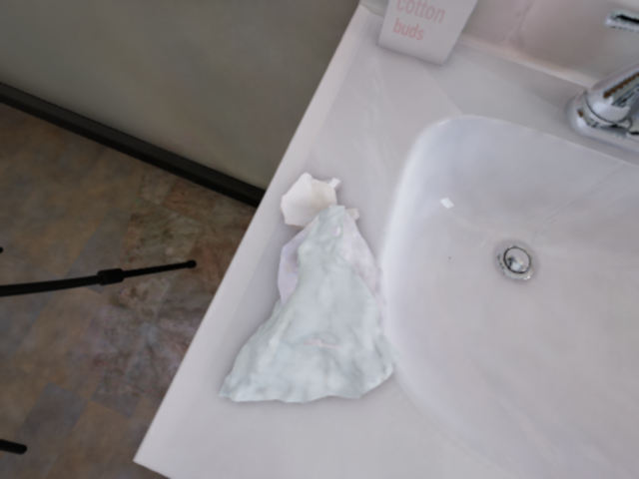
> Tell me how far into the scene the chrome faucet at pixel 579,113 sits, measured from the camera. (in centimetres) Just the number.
26.1
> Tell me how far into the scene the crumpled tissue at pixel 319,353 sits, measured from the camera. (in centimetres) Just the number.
19.2
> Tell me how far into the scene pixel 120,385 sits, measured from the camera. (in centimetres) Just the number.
94.3
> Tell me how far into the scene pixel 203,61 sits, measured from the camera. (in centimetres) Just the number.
52.3
